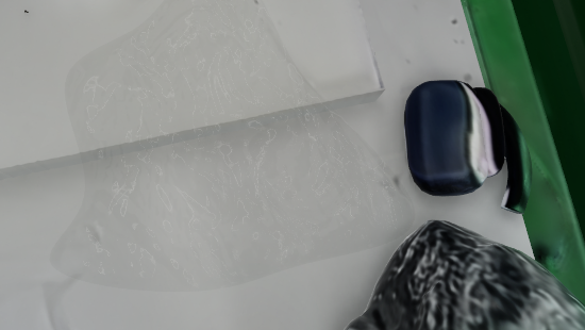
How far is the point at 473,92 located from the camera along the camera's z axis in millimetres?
305

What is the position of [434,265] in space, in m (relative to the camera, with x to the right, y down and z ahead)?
(0.068, 0.048, 0.255)

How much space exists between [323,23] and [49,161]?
0.16 m

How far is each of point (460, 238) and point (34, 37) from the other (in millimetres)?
237

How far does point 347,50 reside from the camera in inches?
11.83

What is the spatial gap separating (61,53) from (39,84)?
19 millimetres

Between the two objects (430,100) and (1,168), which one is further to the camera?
(430,100)

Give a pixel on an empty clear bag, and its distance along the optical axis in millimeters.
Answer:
(195,154), 272 millimeters

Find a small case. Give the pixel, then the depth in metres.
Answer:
(469, 136), 0.296 metres

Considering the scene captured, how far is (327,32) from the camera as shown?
30.1 centimetres

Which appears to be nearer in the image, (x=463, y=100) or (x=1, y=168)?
(x=1, y=168)

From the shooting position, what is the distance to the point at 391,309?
0.26 m

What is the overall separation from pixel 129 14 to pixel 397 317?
0.675 ft

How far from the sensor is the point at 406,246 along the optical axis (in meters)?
0.27

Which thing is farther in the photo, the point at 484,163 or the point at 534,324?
the point at 484,163

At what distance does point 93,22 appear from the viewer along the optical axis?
28.9 cm

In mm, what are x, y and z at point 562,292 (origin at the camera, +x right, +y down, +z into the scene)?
(126, 59, 249)

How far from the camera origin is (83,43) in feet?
0.94

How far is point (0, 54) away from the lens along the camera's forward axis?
0.28 m
